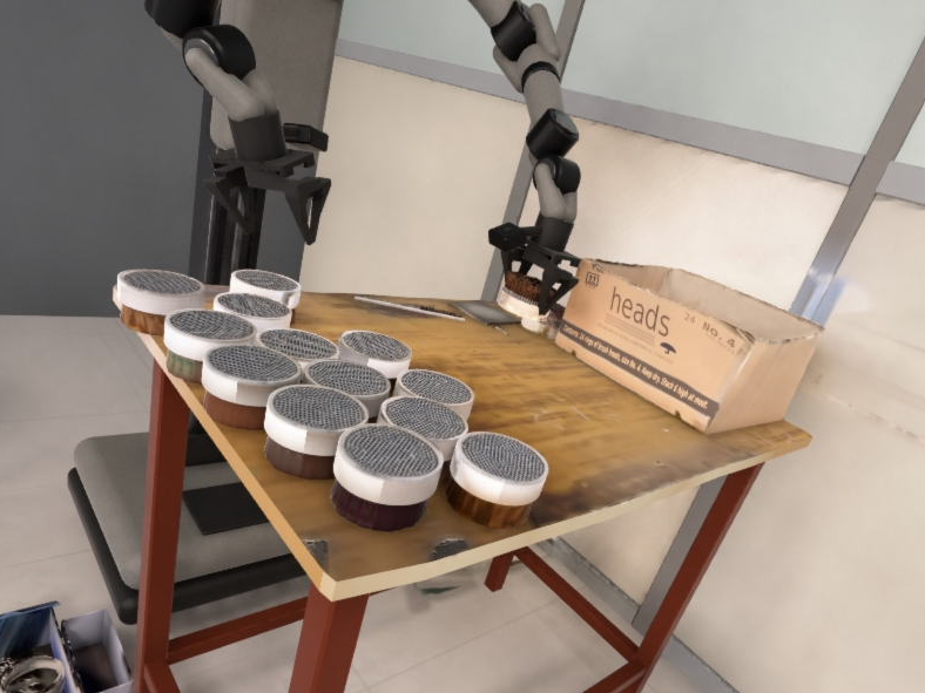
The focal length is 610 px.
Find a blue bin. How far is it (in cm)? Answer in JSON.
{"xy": [21, 632], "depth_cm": 107.0}
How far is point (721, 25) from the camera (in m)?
1.350
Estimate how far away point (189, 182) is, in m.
2.352
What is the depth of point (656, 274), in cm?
120.7
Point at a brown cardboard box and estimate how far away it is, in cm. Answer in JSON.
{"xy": [730, 341], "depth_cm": 85.0}
